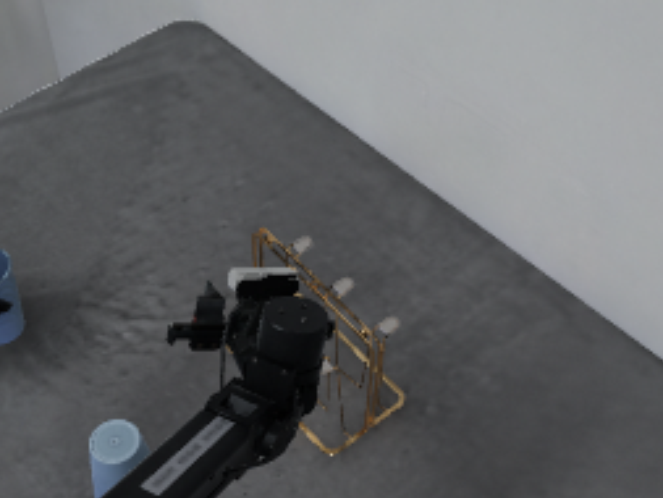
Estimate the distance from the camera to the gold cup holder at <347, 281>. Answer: 1.32 m
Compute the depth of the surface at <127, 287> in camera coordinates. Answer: 1.50 m
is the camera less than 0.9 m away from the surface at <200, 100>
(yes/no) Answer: no
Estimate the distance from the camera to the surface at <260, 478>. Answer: 1.31 m
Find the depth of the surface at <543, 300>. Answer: 1.48 m
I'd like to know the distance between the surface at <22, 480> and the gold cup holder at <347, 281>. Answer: 0.46 m
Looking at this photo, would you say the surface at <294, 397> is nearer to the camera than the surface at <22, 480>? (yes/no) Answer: yes
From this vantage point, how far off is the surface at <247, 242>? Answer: 1.55 m
